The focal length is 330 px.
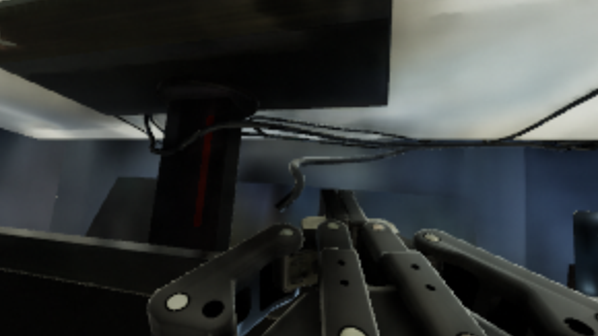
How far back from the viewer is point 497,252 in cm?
43.8

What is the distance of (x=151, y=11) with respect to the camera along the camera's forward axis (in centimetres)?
18.2

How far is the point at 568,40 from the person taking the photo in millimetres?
214

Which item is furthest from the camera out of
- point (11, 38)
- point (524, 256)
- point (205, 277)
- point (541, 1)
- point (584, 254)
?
point (524, 256)

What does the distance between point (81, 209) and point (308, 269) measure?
0.623 meters

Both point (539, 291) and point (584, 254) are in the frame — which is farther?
point (584, 254)

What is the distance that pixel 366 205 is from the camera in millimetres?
437

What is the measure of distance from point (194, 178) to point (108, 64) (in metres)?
0.108

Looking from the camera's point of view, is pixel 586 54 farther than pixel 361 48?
Yes

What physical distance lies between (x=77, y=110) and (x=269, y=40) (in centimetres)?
33.1

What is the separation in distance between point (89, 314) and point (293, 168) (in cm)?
16.0

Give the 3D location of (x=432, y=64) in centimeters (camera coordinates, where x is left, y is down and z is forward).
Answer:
(-9.4, -7.4, 24.9)

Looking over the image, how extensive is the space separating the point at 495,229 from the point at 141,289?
43.2 centimetres

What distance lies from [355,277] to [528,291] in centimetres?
5.1

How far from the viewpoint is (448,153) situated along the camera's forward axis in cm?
47.4

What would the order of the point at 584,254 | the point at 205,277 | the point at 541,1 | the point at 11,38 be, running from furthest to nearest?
the point at 584,254, the point at 11,38, the point at 541,1, the point at 205,277

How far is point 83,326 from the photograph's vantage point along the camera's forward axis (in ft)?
0.595

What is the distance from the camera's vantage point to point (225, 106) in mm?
265

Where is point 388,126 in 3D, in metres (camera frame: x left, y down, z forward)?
(-0.099, -0.047, 0.390)

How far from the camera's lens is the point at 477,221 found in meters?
0.450

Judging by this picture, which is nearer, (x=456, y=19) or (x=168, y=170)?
(x=456, y=19)

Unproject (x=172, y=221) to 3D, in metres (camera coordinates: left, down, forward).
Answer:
(0.104, 0.044, 0.255)

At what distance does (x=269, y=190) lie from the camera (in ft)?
1.507
